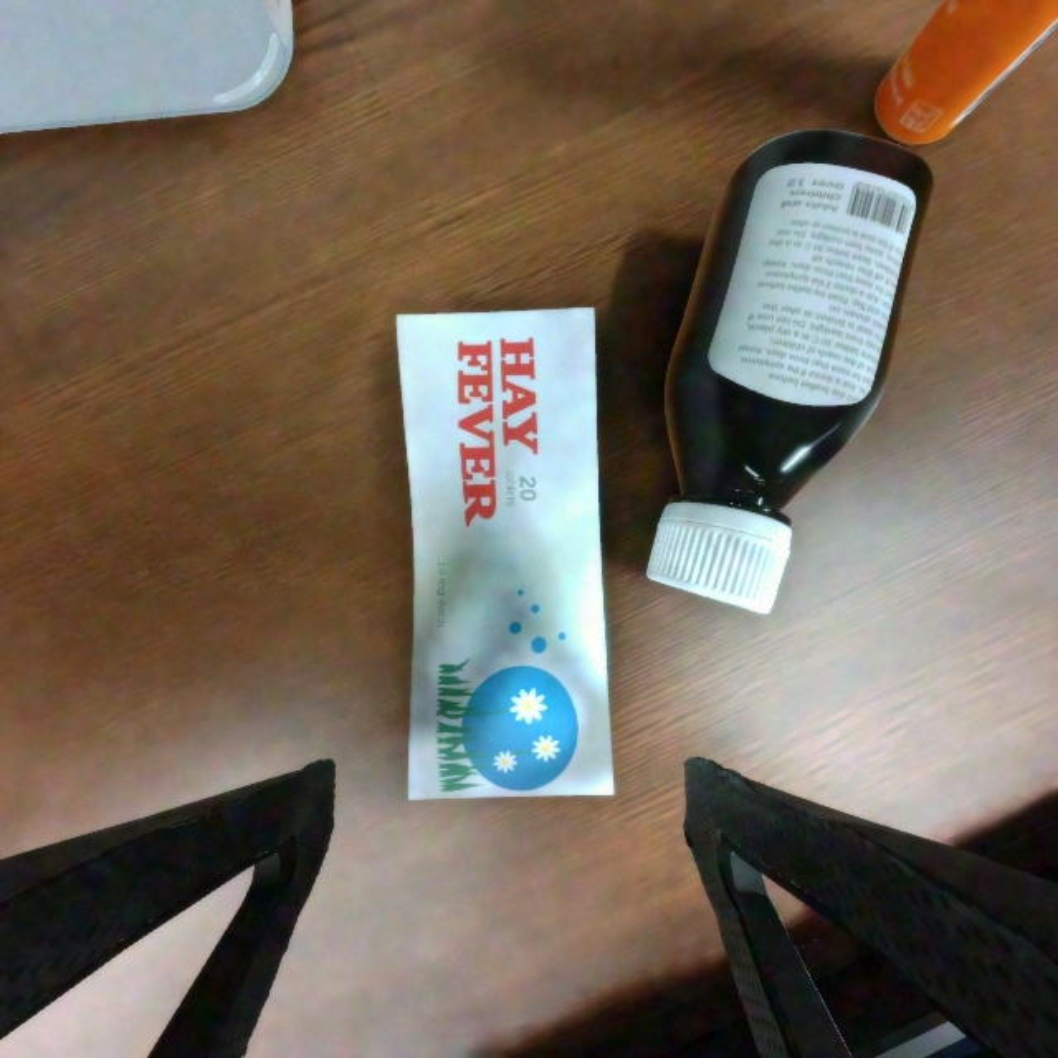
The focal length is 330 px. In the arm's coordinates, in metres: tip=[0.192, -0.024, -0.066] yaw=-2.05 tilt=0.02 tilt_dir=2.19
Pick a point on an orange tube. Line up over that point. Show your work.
Orange tube: at (946, 66)
Spot straight below the gripper: (511, 767)
Error right in the picture: about 0.120 m
Error up in the picture: about 0.187 m
Picture right, in the arm's axes = (cos(yaw), sin(yaw)) = (cos(-2.05), sin(-2.05)) = (-0.461, -0.887)
Picture up, in the arm's axes = (-sin(yaw), cos(yaw)) = (0.887, -0.461)
Move = error right * picture right + error up * picture up = 0.120 * (-0.461, -0.887) + 0.187 * (0.887, -0.461) = (0.111, -0.193) m
New position = tip + move = (0.192, -0.024) + (0.111, -0.193) = (0.303, -0.217) m
Distance to move = sqrt(0.111^2 + (-0.193)^2) = 0.223 m
Lined up to begin with (within 0.02 m)? 0.223 >= 0.02, so no
